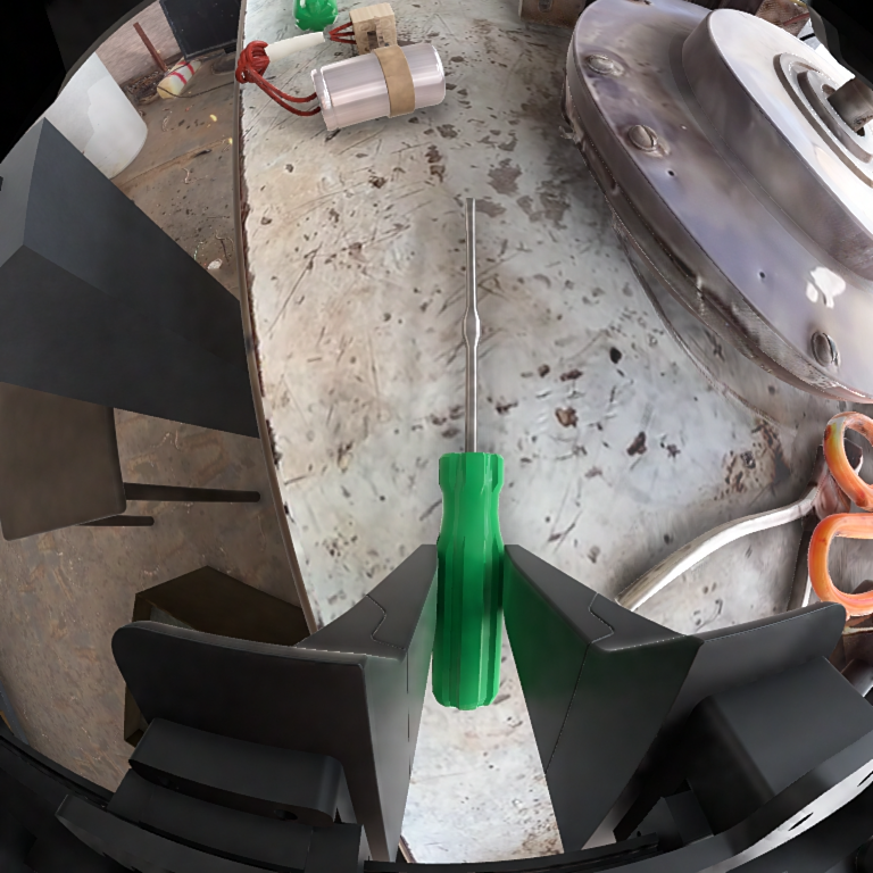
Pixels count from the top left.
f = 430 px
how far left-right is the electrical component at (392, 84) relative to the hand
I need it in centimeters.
left 2.3 centimeters
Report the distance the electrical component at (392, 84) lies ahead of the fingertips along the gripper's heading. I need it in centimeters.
5.1 centimeters
